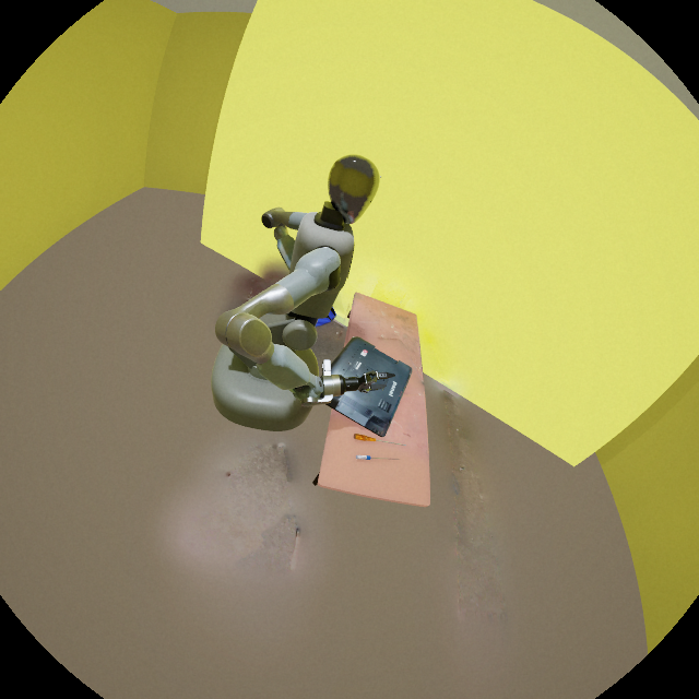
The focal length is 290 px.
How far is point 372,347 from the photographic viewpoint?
56.39 inches

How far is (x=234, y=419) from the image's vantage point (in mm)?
1345

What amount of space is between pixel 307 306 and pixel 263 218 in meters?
0.577

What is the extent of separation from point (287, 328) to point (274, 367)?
1.345 ft

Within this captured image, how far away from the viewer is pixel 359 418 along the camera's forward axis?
1141 mm

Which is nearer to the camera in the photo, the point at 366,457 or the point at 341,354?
the point at 366,457

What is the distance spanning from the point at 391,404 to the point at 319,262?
67.6cm

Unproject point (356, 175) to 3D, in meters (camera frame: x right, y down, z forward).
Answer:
(0.022, -0.546, 0.811)

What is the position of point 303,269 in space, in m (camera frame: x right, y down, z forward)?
(-0.130, -0.226, 0.799)

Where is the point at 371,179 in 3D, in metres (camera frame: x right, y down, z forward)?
(0.071, -0.542, 0.831)

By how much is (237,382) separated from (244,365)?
0.112 meters

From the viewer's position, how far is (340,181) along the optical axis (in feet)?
2.720

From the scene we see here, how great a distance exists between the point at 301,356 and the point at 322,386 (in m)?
0.635

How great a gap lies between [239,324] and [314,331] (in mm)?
566

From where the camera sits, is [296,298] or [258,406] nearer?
[296,298]

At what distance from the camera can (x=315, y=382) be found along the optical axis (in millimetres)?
922

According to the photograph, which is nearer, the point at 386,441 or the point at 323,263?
the point at 323,263

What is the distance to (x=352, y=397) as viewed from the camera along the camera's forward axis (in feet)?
3.828

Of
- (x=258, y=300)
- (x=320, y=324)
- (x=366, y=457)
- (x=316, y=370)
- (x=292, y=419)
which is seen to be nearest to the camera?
(x=258, y=300)

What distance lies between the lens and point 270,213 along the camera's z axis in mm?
1293

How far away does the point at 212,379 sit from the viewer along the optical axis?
1321 mm

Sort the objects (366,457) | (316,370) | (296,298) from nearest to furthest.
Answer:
(296,298) → (366,457) → (316,370)

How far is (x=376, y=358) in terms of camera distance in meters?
1.382
